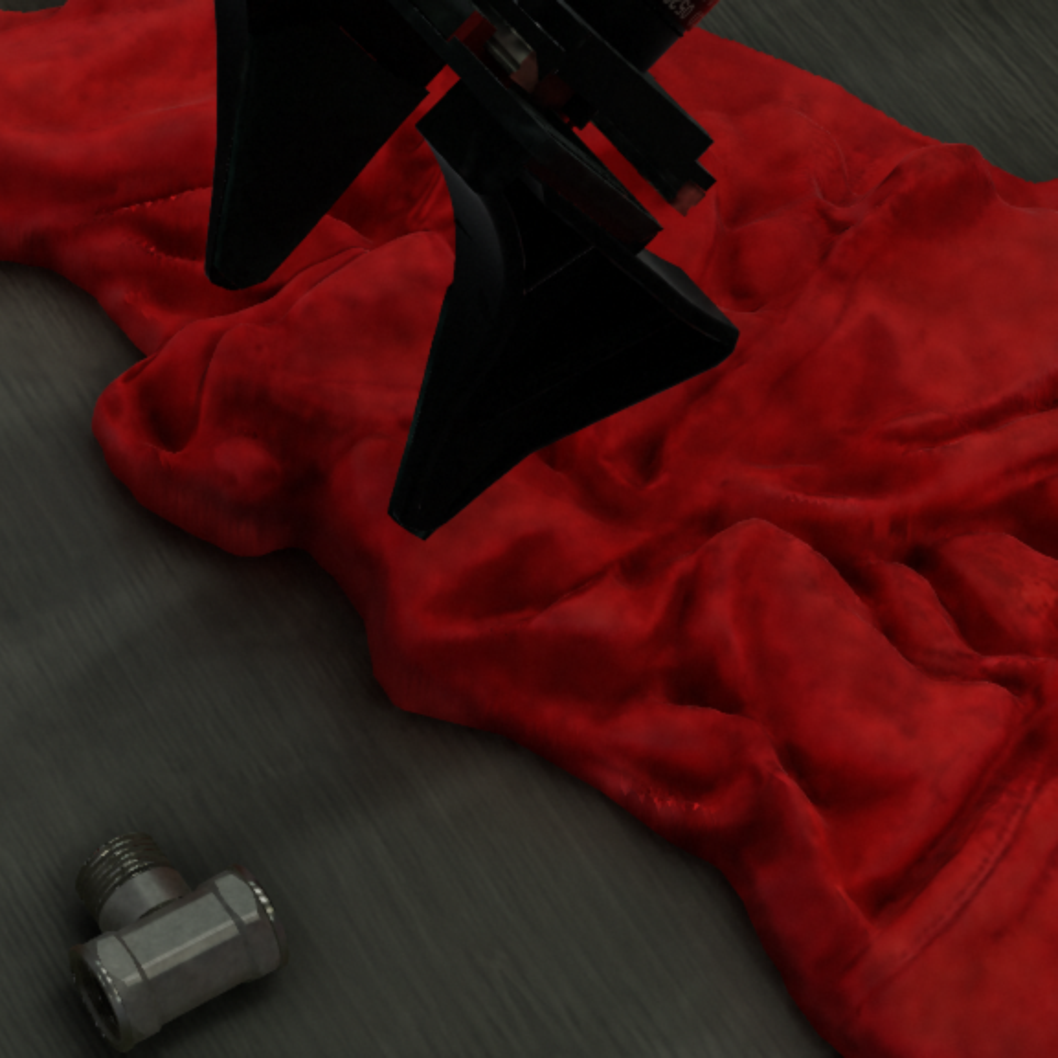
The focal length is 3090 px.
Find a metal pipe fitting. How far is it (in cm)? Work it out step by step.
Pixel: (188, 948)
Endpoints: (71, 971), (251, 874)
Size in the image = sqrt((251 - 71)**2 + (971 - 874)**2) = 204 px
True size ~ 4.5 cm
Depth = focal length * true size / size in the image = 3090 * 4.5 / 204 = 68.2 cm
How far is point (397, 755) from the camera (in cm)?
72.5
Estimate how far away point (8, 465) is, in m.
0.77
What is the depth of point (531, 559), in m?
0.72
